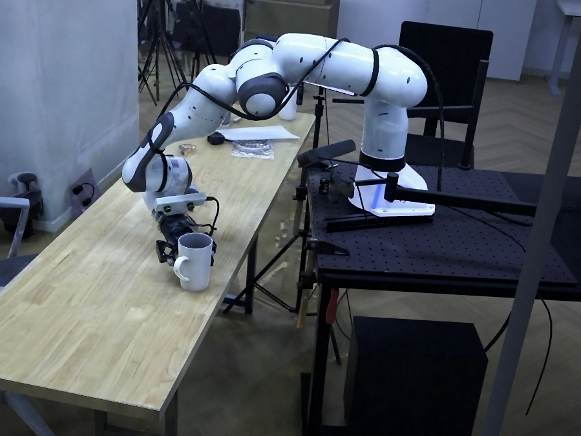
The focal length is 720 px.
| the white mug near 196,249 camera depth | 1.73 m |
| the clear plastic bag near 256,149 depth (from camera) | 2.65 m |
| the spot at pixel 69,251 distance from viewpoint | 1.92 m |
